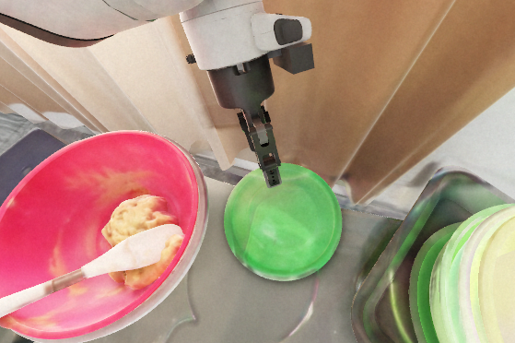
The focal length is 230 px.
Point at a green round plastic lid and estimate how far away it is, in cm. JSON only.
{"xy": [283, 214], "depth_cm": 38.4}
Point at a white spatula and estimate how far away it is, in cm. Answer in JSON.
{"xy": [137, 244], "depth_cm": 30.2}
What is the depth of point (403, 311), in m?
0.324
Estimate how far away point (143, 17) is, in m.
0.167
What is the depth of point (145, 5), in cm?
15.1
